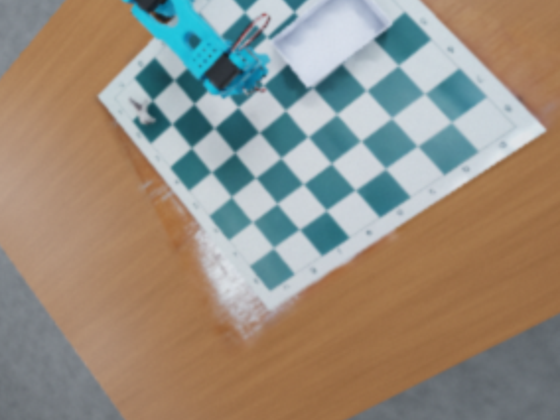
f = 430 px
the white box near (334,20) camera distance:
671 millimeters.
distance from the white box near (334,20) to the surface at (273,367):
619 millimeters.
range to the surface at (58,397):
1891 millimeters.
